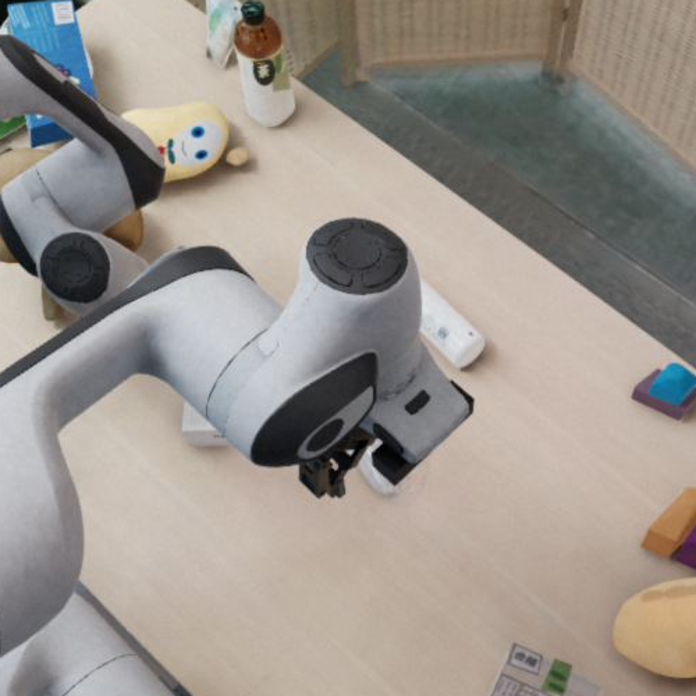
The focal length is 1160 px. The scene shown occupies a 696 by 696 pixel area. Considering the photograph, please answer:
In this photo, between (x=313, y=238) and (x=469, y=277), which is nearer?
(x=313, y=238)

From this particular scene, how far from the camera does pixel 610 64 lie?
2410 mm

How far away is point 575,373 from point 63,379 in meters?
0.828

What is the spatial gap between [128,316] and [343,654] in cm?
62.6

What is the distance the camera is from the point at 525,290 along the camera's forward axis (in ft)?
4.900

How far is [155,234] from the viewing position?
1.574 meters

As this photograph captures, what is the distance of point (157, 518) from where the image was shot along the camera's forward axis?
1.375 metres

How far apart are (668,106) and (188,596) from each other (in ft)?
5.035

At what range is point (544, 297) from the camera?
1.487m

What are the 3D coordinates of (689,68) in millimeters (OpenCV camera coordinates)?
(663, -541, 2232)

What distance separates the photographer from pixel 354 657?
1.280m

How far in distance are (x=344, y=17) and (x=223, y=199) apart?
1023 millimetres

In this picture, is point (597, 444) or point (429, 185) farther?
point (429, 185)

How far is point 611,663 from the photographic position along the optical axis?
125.8cm

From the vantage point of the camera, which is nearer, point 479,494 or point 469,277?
point 479,494

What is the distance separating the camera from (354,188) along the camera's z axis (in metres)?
1.590

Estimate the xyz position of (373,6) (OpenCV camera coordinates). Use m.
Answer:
(0.055, -0.724, 2.459)
